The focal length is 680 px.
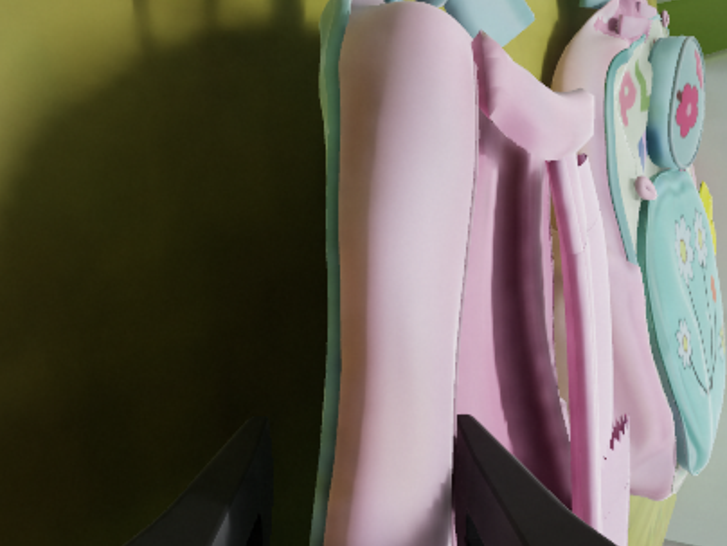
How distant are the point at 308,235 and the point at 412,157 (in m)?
0.11

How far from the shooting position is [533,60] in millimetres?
363

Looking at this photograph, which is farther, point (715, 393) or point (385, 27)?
point (715, 393)

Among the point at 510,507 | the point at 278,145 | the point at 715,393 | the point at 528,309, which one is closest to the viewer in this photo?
the point at 510,507

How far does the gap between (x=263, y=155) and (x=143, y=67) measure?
42 millimetres

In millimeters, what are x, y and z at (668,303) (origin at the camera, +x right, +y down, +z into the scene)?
(170, 16, 389)

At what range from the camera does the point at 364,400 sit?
0.247 ft

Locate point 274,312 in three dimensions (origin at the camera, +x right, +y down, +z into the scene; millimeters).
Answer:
(-24, 10, 181)

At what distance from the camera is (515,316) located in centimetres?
19.3

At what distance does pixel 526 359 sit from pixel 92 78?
0.14m

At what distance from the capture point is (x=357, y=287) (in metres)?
0.08

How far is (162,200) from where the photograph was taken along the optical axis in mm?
148

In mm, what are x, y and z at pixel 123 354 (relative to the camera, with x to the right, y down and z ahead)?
(-49, 16, 140)

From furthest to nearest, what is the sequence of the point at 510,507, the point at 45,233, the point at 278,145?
the point at 278,145, the point at 45,233, the point at 510,507

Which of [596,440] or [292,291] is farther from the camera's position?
[292,291]

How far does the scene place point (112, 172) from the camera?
136mm

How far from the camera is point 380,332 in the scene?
77 mm

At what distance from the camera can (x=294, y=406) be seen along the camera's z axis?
7.47 inches

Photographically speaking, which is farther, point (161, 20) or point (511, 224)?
point (511, 224)

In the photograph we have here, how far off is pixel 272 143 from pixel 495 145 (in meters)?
0.06

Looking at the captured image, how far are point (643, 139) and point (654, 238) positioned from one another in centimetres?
7.4

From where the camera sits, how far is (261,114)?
6.90 inches

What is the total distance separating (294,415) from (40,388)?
79 millimetres
